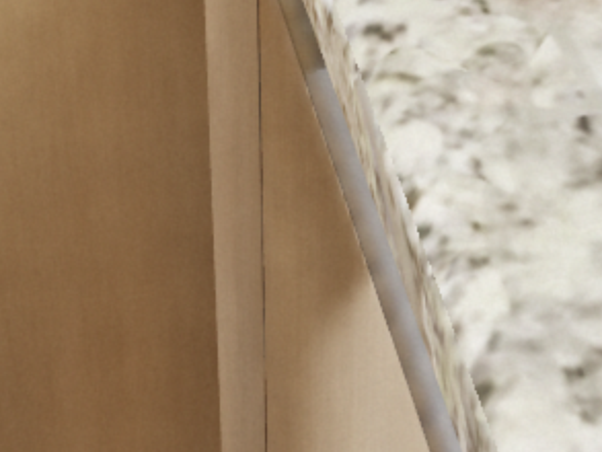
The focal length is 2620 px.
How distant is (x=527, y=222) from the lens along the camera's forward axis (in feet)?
1.443

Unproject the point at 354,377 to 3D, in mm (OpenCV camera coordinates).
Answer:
(15, 44, 762)

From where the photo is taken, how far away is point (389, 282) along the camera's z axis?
530mm

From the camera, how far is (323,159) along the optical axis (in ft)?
2.471

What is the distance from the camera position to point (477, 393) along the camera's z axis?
41.8cm

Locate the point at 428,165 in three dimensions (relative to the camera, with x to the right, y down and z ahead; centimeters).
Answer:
(2.2, -1.0, 45.0)

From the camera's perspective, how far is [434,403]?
0.508 m

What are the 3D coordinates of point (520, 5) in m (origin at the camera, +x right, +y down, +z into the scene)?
(0.040, -0.040, 0.478)

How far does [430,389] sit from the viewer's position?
20.08 inches

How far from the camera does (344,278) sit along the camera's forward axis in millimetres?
752

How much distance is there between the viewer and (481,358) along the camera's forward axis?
0.420 meters

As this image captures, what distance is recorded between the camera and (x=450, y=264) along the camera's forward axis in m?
0.434
